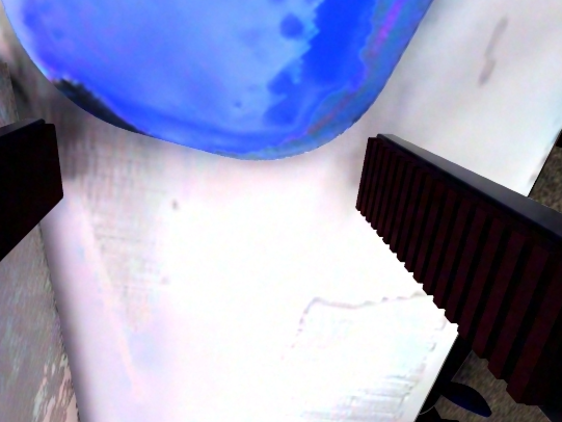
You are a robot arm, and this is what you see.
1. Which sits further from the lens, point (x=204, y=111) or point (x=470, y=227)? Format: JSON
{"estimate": "point (x=204, y=111)"}
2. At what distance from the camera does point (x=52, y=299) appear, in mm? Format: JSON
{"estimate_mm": 129}
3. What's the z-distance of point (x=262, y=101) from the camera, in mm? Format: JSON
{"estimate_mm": 105}
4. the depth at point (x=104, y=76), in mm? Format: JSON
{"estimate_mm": 100}
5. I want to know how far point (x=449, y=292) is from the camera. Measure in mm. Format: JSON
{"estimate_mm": 75}
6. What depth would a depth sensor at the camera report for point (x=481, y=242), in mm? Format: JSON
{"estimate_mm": 66}
